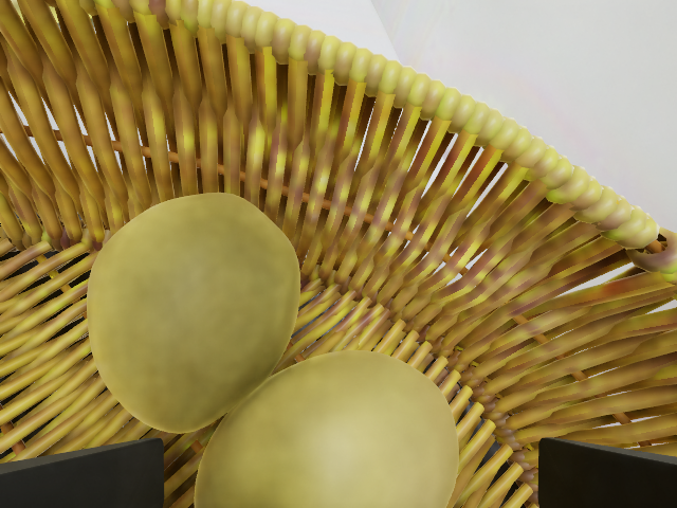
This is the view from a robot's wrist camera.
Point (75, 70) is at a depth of 7.8 centimetres.
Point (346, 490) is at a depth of 7.0 centimetres.
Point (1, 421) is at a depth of 9.7 centimetres.
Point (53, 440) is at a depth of 9.9 centimetres.
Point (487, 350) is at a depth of 12.6 centimetres.
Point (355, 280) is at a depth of 13.0 centimetres.
